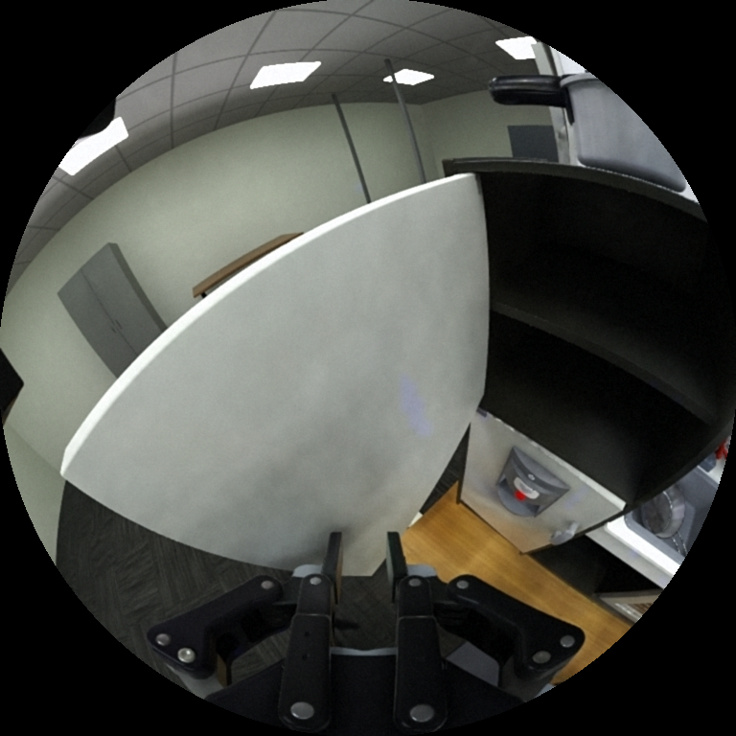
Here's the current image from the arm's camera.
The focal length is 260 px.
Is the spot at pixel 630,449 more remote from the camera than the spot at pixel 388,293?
yes
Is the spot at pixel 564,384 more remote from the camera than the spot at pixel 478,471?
no
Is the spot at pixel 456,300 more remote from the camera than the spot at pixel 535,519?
no
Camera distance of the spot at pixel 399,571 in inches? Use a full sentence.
The picture puts the spot at pixel 399,571 at a depth of 3.2 inches.
